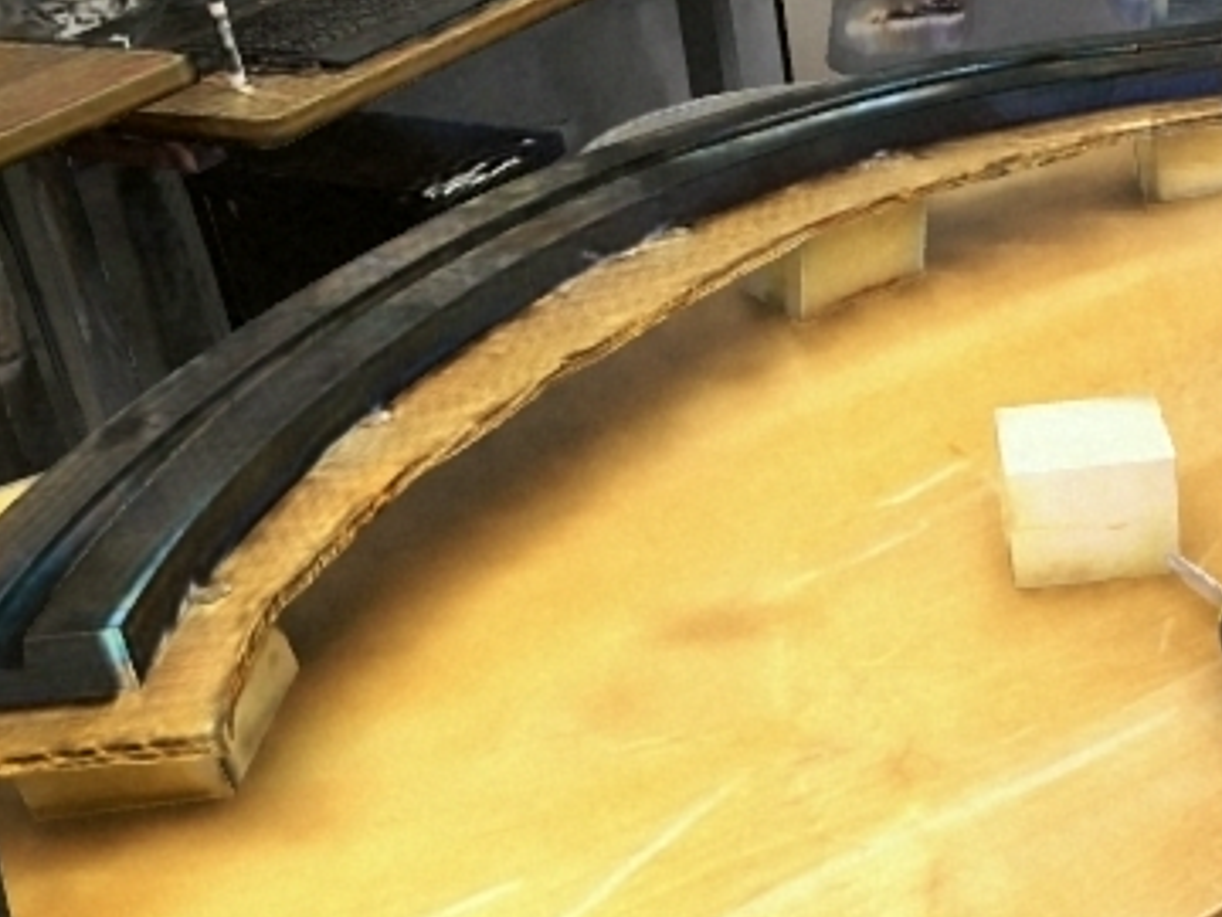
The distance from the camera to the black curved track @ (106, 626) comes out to 17.8 inches.
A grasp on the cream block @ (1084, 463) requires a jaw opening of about 2.1 inches.
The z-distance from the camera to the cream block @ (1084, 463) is 21.1 inches.
